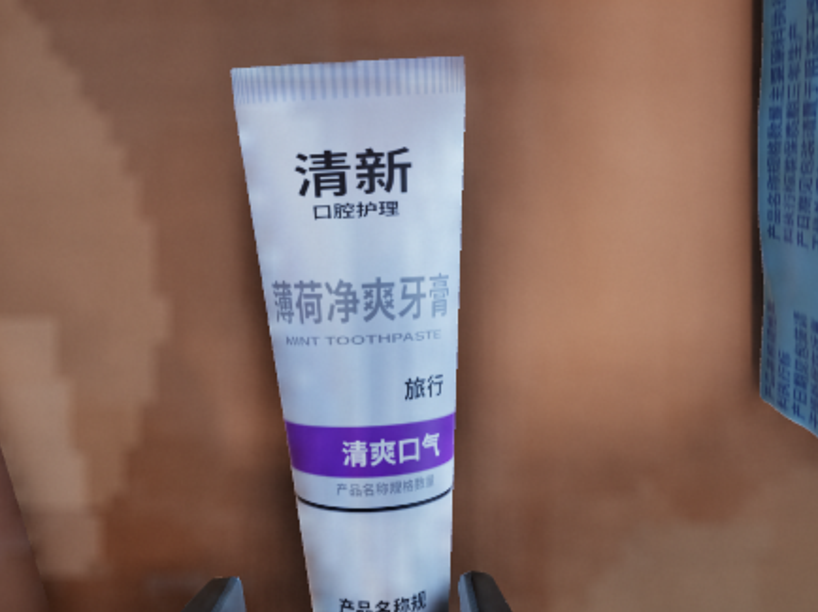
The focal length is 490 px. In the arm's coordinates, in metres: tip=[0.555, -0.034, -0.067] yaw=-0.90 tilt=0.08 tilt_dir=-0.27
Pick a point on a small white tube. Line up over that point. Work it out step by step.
Small white tube: at (368, 196)
Spot straight below the gripper: (352, 552)
Gap right in the picture: about 0.003 m
Gap up in the picture: about 0.069 m
Picture right, in the arm's axes = (cos(yaw), sin(yaw)) = (cos(-0.90), sin(-0.90)) = (0.622, -0.783)
Picture up, in the arm's axes = (-sin(yaw), cos(yaw)) = (0.783, 0.622)
Move = gap right * picture right + gap up * picture up = 0.003 * (0.622, -0.783) + 0.069 * (0.783, 0.622) = (0.056, 0.041) m
Target = tip + move = (0.555, -0.034) + (0.056, 0.041) = (0.611, 0.007) m
Distance to move = sqrt(0.056^2 + 0.041^2) = 0.069 m
Lined up to begin with (within 0.02 m)? 0.069 >= 0.02, so no
